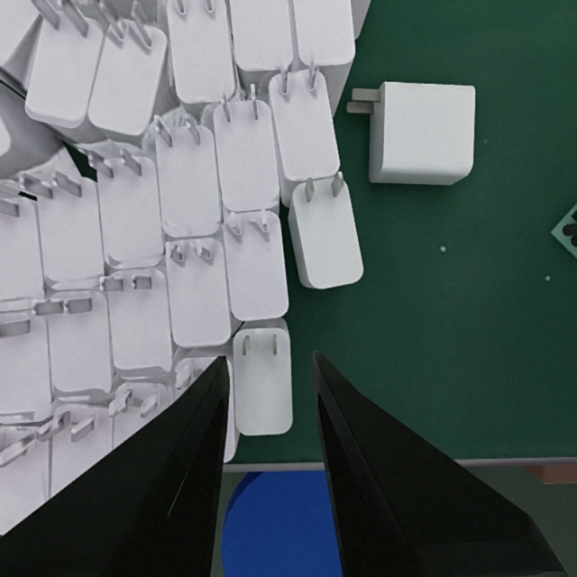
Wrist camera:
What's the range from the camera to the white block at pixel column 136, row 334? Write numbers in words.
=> fourteen centimetres
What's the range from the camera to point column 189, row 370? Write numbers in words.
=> fourteen centimetres
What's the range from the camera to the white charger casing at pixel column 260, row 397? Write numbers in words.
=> fourteen centimetres
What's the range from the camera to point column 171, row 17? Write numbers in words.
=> fourteen centimetres
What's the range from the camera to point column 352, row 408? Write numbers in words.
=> seven centimetres
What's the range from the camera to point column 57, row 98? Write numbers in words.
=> fourteen centimetres
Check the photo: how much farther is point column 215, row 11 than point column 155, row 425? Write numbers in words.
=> seven centimetres
